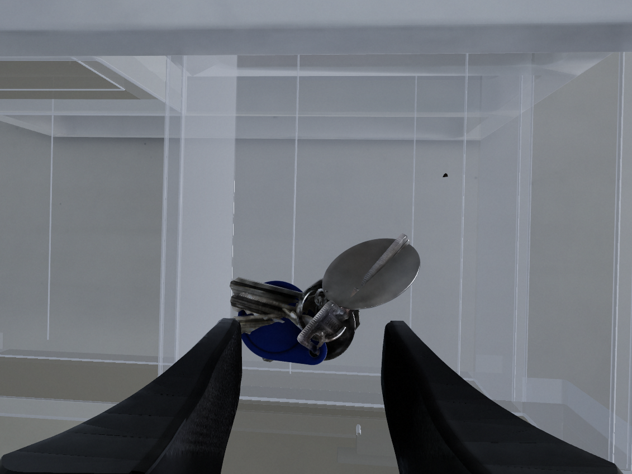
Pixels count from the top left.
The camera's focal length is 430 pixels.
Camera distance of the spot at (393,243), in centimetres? 17.3 centimetres
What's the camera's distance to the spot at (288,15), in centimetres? 10.4 centimetres
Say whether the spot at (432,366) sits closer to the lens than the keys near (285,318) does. yes
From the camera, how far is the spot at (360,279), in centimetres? 17.1 centimetres
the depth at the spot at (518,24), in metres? 0.100 metres
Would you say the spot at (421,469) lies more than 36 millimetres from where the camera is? yes
